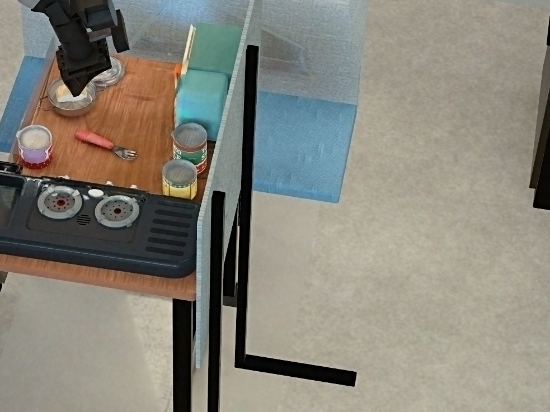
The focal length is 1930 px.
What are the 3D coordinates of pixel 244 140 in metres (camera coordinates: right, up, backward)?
(-0.061, 0.130, -3.808)

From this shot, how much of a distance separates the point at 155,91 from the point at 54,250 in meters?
0.480

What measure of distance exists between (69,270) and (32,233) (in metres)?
0.096

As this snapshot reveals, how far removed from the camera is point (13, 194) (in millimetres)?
3710

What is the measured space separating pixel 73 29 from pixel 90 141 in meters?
0.244

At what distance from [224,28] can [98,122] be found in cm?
31.4

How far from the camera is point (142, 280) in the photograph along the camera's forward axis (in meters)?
3.604

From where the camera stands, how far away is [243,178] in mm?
3895

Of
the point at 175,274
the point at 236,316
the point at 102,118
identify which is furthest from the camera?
the point at 236,316

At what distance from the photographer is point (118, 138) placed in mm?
3835

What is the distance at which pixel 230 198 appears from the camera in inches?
147.15

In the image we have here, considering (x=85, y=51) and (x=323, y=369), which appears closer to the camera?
(x=85, y=51)

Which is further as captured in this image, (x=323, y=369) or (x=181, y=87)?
(x=323, y=369)

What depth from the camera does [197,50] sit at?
12.490ft

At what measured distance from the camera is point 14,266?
3.616 metres

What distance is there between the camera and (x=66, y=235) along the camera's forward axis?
3.613m

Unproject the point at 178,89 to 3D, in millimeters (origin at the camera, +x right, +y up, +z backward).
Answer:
(-186, 227, -3745)
